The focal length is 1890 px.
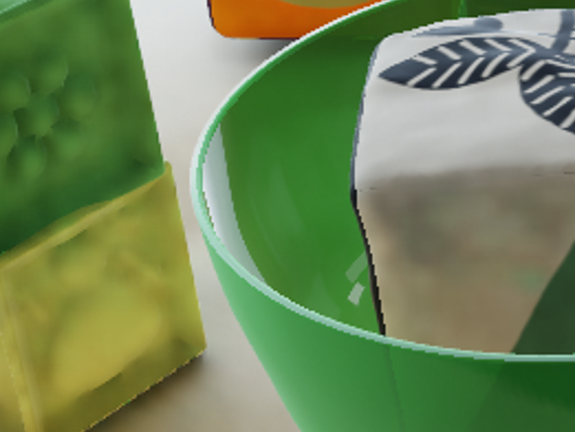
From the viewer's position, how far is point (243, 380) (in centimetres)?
45.7

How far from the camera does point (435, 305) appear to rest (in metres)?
0.34

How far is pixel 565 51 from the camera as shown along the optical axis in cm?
37.2

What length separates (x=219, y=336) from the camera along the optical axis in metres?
0.47

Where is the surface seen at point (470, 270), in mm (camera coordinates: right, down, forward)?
(33, 10, 341)

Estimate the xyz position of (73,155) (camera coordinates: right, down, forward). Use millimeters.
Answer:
(-47, -13, 423)

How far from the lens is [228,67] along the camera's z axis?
1.965 ft

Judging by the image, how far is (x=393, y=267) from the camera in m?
0.34

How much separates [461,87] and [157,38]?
10.65 inches

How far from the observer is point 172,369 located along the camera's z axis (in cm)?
46.1

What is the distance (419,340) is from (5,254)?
10.9cm

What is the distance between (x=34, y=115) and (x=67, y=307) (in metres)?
0.05

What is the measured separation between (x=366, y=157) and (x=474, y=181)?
0.86 inches

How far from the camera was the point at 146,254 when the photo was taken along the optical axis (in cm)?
44.9
